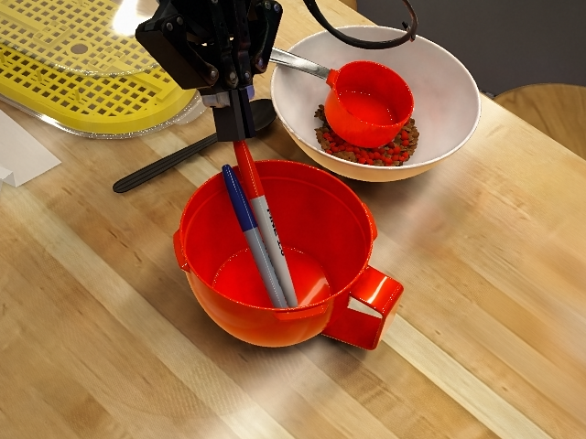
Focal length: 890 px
**Question:** Estimate the camera's range to the red measuring cup near (358,109). [millimetres] Leave out the unit.
**Answer:** 787

**Question:** Estimate the camera's range to the spot at (580,345). [millimetres] Leave out the unit.
**Answer:** 679

**Question:** Estimate the camera's range to the spot at (571,37). [millimetres] Leave out the unit.
**Answer:** 1694

**Question:** Estimate the camera's range to the spot at (476,285). [millimetres] Leave out the unit.
**Answer:** 709

**Question:** Estimate the camera's range to the spot at (422,403). [millimetres] Leave out the unit.
**Answer:** 639

**Question:** Estimate the camera's range to the spot at (560,315). [millimetres] Leave out the unit.
**Answer:** 695

**Question:** 1000 mm — is the spot at (62,373) closer than that to the camera?
**Answer:** yes

